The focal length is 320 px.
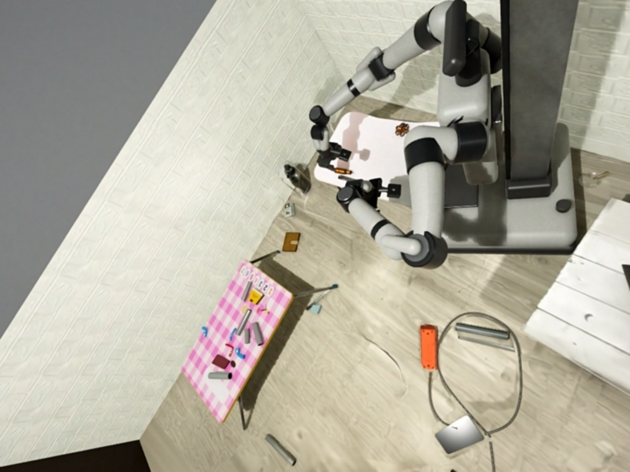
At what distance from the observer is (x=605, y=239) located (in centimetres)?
89.5

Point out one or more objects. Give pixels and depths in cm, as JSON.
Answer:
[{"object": "orange power strip", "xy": [430, 362], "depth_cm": 124.3}, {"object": "dark water bottle", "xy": [300, 185], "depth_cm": 183.2}]

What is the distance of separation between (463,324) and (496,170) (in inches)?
23.77

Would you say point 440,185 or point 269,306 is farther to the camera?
point 269,306

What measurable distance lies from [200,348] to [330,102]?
51.02 inches

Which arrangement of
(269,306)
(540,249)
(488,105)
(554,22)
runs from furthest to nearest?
(269,306) → (540,249) → (488,105) → (554,22)

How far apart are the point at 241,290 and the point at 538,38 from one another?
1.410 meters

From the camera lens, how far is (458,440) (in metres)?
1.136

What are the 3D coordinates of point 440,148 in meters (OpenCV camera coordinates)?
(0.289, -0.202, 0.730)

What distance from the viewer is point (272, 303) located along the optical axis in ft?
4.764

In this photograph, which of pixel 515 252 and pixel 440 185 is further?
pixel 515 252

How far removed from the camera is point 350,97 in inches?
44.05

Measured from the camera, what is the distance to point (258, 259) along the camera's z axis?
1690 mm

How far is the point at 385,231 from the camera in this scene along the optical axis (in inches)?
30.50

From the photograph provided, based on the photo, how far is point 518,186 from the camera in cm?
106.0

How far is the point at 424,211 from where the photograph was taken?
2.303 ft

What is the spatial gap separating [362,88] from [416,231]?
63.5cm

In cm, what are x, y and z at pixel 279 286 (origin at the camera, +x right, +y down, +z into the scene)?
(-16.4, 23.5, 146.3)
